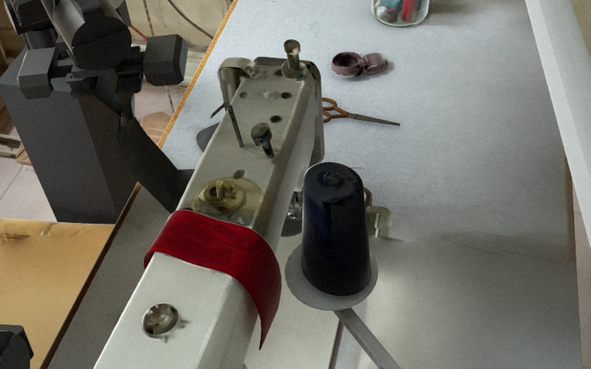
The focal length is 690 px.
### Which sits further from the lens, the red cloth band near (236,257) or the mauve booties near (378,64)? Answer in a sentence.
In this photo, of the mauve booties near (378,64) and the red cloth band near (236,257), the more distant one is the mauve booties.

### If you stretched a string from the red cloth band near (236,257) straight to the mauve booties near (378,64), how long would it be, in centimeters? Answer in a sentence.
The estimated distance from the mauve booties near (378,64) to the red cloth band near (236,257) is 61.3 centimetres.

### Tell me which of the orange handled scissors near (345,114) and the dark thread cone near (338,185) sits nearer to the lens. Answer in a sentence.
From the camera's viewpoint, the closer of the orange handled scissors near (345,114) and the dark thread cone near (338,185) is the dark thread cone.

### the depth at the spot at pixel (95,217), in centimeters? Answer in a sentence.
From where the picture was taken, the spot at pixel (95,217) is about 132.5 centimetres away.

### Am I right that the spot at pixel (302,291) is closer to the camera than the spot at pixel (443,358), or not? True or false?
true

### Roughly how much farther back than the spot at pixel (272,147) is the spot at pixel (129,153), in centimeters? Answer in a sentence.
Depth-wise, the spot at pixel (129,153) exceeds the spot at pixel (272,147) by 20.7 centimetres.

